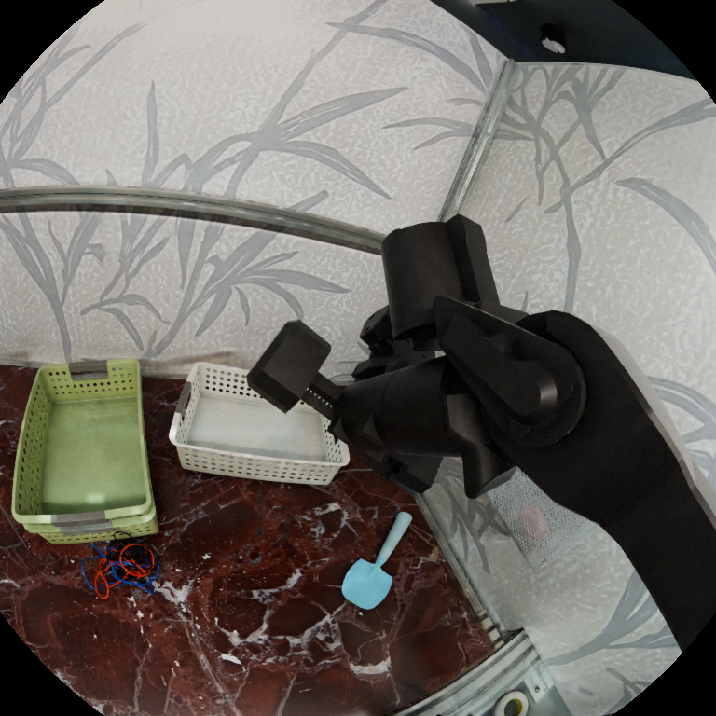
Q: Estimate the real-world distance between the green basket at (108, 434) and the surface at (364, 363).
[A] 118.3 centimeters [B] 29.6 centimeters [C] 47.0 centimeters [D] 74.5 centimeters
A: [C]
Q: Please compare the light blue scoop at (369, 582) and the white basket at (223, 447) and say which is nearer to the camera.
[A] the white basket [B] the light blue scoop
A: [B]
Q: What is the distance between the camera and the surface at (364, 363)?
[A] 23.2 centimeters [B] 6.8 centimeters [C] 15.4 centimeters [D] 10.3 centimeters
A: [A]
